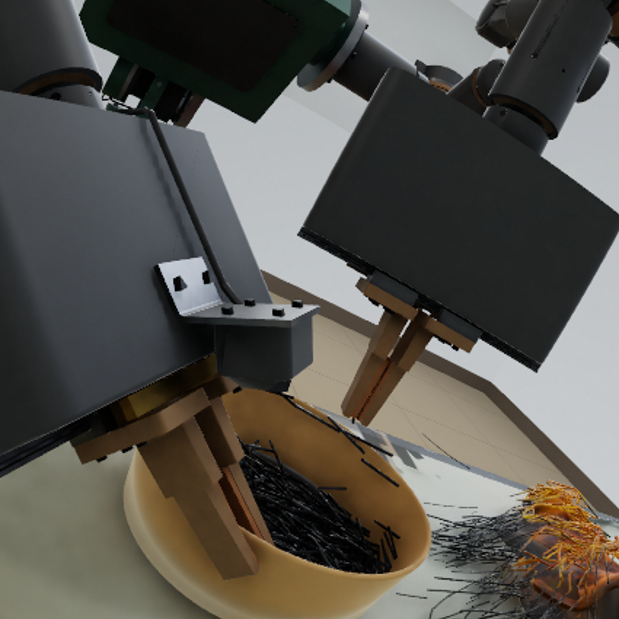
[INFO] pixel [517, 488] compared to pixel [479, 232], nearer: Pixel [479, 232].
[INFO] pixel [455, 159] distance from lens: 25 centimeters.
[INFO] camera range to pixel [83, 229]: 14 centimeters.
